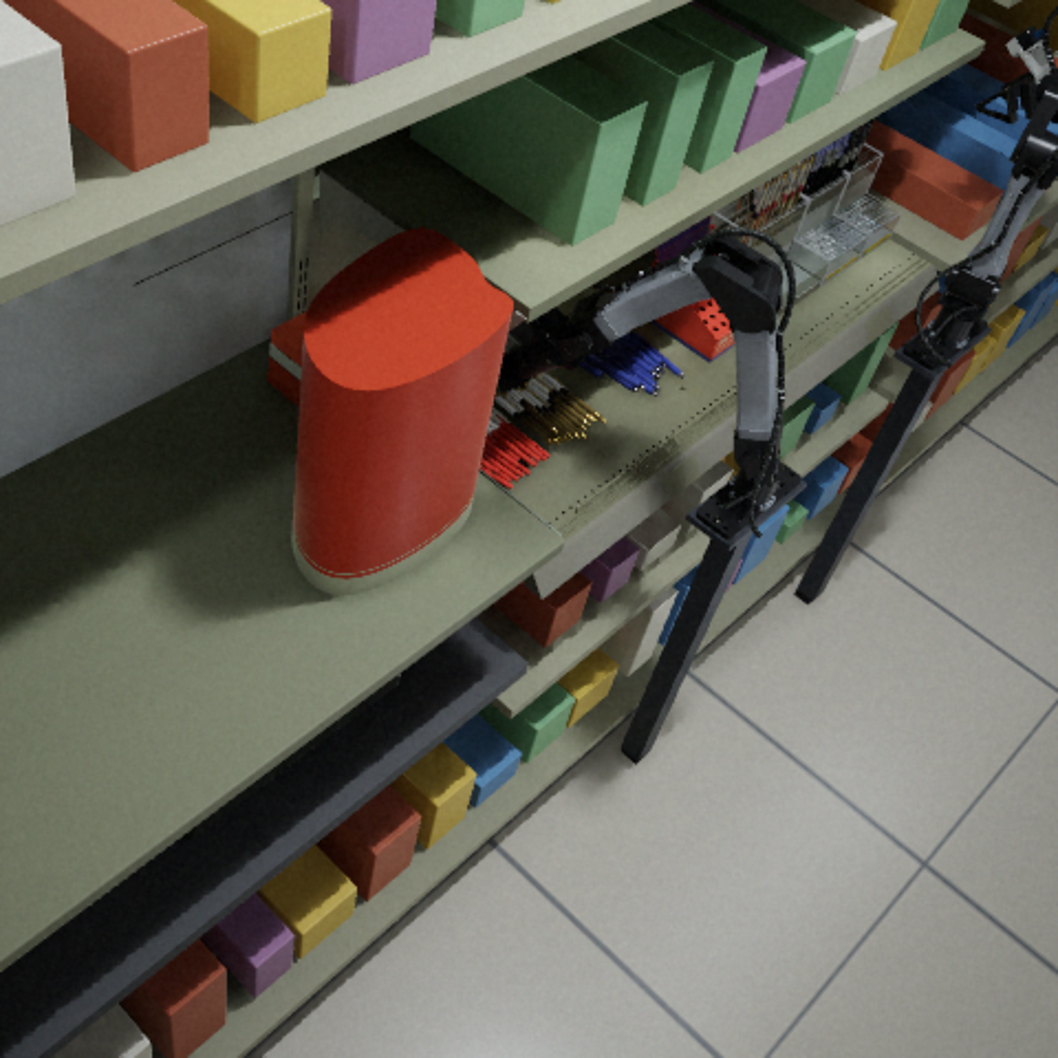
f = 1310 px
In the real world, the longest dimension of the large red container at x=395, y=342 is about 0.47 metres.
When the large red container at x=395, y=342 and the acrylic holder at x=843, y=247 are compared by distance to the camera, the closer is the large red container.
